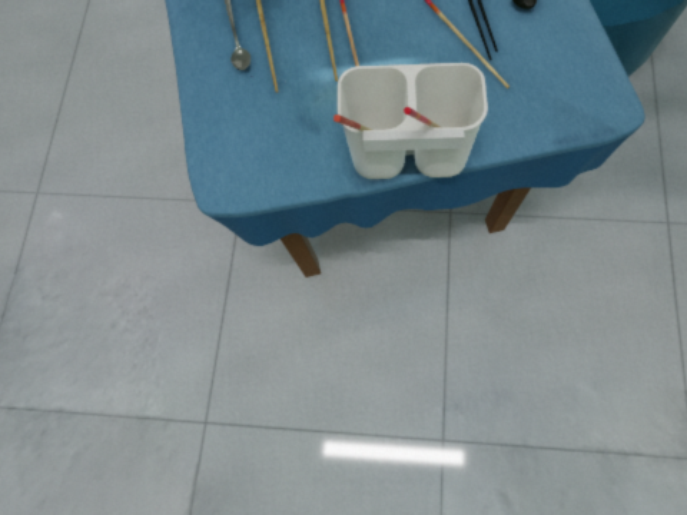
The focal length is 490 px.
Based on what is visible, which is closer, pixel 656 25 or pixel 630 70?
pixel 656 25

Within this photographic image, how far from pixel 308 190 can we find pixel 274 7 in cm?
28.6

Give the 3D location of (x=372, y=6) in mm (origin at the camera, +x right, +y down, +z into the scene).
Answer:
(41, -350, 681)

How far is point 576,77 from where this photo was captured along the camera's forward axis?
620mm

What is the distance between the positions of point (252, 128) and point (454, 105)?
0.846ft

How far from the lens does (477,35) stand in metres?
0.652

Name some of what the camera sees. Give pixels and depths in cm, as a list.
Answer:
- silver spoon [236, 60]: 67.0 cm

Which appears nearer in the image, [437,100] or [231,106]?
[437,100]

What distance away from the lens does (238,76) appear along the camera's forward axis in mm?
666

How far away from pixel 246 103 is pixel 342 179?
0.169m

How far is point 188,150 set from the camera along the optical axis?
0.640 metres

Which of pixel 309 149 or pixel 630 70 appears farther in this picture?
pixel 630 70

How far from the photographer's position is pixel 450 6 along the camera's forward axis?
0.670 meters

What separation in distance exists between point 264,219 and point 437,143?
0.257 meters

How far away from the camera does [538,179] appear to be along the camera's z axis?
69.1 cm

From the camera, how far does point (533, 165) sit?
0.632 metres

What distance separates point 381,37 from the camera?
66.4 cm

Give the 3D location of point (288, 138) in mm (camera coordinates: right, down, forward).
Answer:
(-70, -153, 632)
